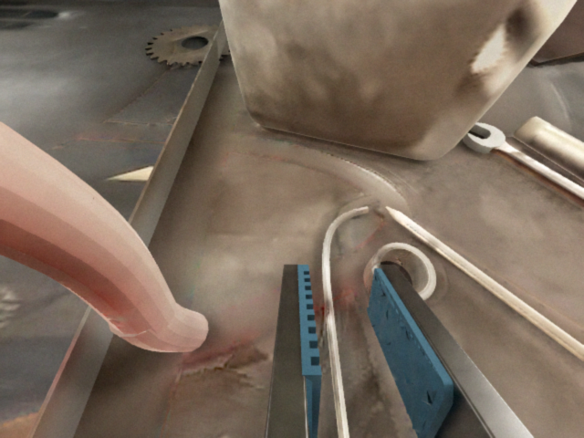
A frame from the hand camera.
nearer the camera, the small grey ring located at (416, 264) or the small saw blade located at (164, 47): small grey ring
camera-to-thin hook rod located at (328, 305) distance (mm): 106
the small grey ring located at (416, 264) → the pinkish hose located at (101, 272) length (mm): 127
